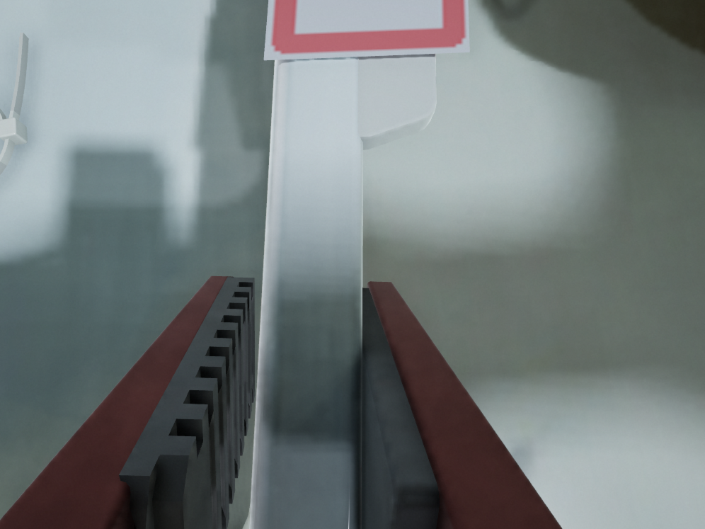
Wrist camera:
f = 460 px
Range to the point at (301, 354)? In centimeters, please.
5 cm.
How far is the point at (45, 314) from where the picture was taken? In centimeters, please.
12 cm.
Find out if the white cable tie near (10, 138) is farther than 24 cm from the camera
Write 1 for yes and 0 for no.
0
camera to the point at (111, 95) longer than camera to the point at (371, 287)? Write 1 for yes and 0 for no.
1
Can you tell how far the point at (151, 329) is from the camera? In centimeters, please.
13 cm.
